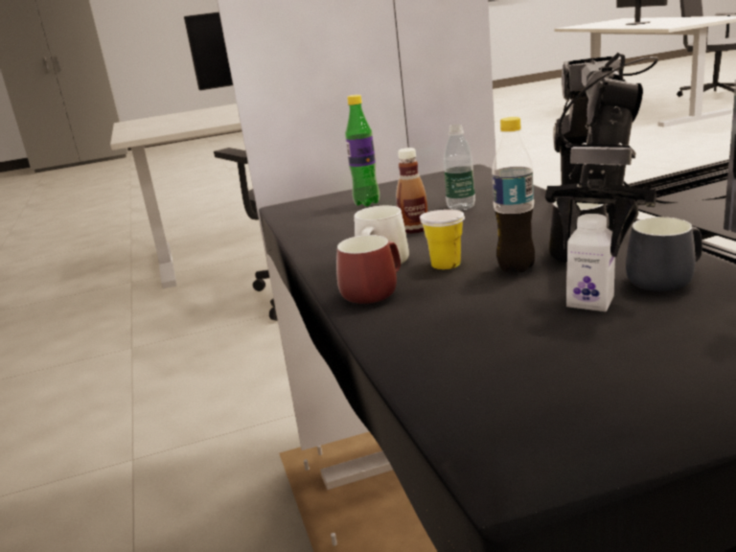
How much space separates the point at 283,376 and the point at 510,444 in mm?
1773

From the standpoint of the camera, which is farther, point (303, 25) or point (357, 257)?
point (303, 25)

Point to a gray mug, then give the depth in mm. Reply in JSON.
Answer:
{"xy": [663, 261], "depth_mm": 951}

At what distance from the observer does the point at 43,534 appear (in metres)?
1.785

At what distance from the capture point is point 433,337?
933mm

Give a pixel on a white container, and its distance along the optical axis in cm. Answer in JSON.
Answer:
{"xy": [583, 255], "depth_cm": 92.6}

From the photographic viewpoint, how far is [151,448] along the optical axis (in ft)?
6.849

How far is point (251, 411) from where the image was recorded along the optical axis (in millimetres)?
2217

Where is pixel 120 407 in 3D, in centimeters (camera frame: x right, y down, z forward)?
(-84.4, 44.9, 233.7)

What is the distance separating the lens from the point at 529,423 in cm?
72.9

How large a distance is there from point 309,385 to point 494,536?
132.3 cm

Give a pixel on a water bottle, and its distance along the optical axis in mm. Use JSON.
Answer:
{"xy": [466, 198], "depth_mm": 1435}

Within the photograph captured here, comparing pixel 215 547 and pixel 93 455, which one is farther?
pixel 93 455

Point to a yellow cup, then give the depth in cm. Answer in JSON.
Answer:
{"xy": [436, 219], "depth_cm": 118.0}

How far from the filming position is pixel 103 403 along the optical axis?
2.375 meters

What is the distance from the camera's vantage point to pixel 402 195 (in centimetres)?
131.8

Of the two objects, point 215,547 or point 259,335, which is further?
point 259,335

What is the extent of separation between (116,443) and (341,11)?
1453mm

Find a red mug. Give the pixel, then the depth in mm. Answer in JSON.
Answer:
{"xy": [356, 280], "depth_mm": 1034}

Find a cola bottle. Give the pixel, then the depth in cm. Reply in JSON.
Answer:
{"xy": [514, 151], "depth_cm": 103.2}

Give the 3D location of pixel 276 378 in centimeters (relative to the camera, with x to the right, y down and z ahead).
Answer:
(-32.0, 35.7, 240.0)

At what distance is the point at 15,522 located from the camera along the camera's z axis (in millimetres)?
1841

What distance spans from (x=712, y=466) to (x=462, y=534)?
0.240m
